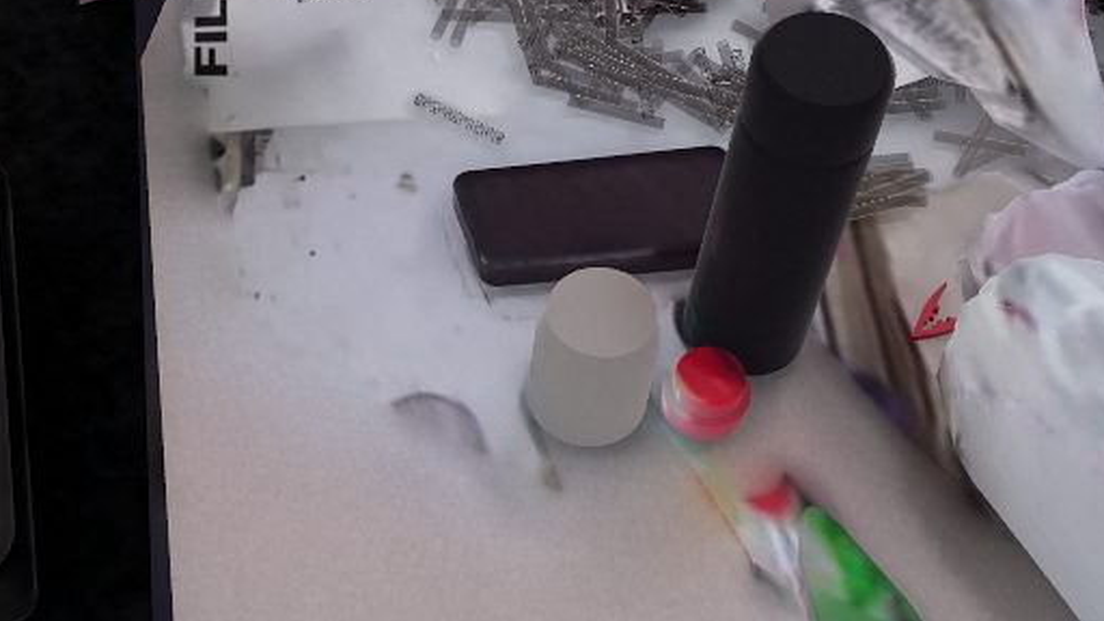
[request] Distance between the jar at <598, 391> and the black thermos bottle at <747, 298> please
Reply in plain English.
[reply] From the jar at <598, 391> to the black thermos bottle at <747, 298> it is 9.2 centimetres.
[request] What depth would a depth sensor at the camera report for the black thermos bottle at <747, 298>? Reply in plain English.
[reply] Seen from the camera, the black thermos bottle at <747, 298> lies at a depth of 97.2 centimetres.
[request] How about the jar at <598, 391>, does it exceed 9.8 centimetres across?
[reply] No.
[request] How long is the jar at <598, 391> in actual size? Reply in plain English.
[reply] The overall length of the jar at <598, 391> works out to 9.4 centimetres.
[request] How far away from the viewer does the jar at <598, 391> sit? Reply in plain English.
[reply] Seen from the camera, the jar at <598, 391> lies at a depth of 94.9 centimetres.
